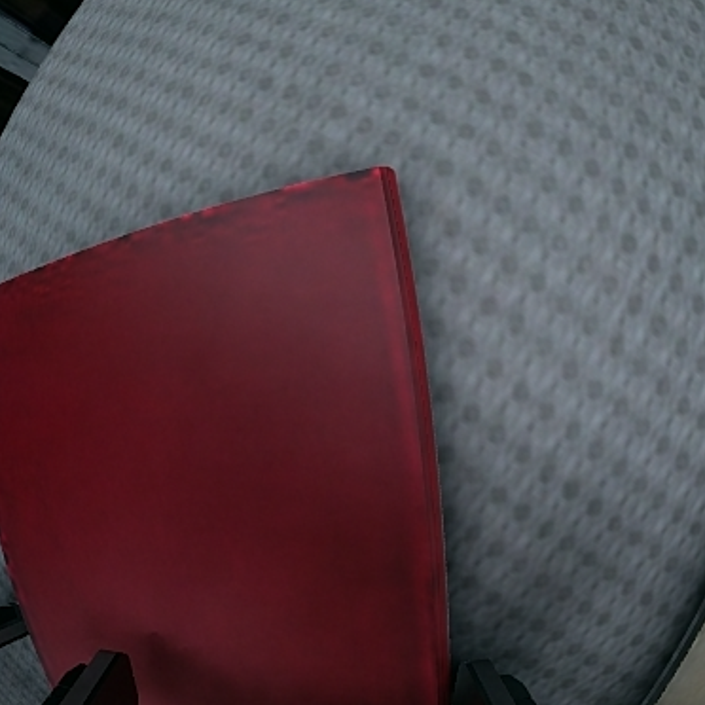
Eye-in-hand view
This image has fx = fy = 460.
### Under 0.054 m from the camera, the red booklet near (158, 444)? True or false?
false

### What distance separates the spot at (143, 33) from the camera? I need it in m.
0.117 m

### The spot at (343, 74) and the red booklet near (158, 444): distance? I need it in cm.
10.4 cm

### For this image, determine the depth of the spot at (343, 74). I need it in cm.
10.5 cm

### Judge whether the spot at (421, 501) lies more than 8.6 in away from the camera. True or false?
false

